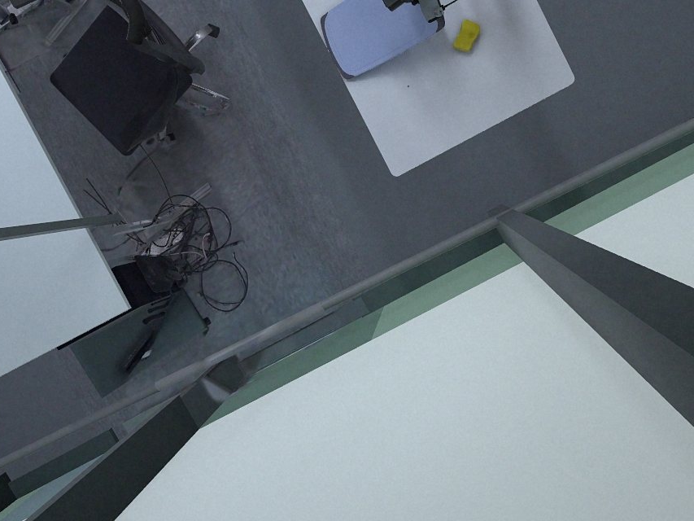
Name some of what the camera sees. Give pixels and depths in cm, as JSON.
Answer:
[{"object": "yellow sponge", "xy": [469, 28], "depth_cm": 203.8}]

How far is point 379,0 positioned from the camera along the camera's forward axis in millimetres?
2009

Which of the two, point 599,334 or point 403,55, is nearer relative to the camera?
point 599,334

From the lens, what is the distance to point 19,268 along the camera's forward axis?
2.398m

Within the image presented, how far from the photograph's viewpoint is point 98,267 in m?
2.352

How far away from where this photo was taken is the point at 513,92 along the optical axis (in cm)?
206.4

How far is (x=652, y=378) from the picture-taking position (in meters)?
0.876

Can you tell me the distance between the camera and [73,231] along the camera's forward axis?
7.698ft

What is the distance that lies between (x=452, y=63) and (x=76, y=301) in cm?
164.2

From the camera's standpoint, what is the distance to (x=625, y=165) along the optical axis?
8.950 ft

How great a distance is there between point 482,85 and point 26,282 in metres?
1.846

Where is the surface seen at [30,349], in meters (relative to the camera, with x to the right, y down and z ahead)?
(-1.244, 0.350, 2.439)

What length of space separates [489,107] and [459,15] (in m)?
0.314

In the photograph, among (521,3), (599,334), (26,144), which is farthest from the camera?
(26,144)

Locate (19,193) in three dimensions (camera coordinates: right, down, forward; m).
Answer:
(-1.242, -0.255, 2.356)

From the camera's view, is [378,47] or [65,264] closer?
[378,47]

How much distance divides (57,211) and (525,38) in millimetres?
1787

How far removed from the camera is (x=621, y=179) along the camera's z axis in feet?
8.982
